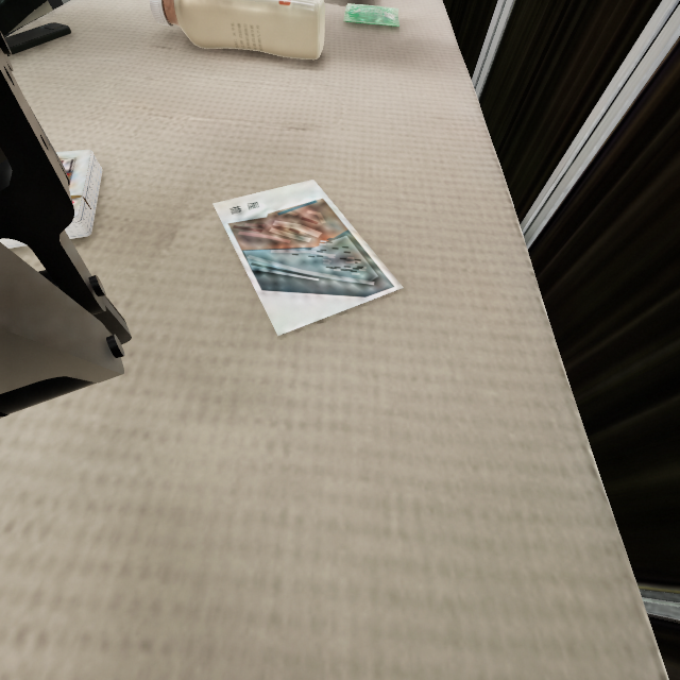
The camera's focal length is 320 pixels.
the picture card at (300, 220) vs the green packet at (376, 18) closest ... The picture card.
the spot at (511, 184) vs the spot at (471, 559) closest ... The spot at (471, 559).
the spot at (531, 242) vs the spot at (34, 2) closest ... The spot at (34, 2).
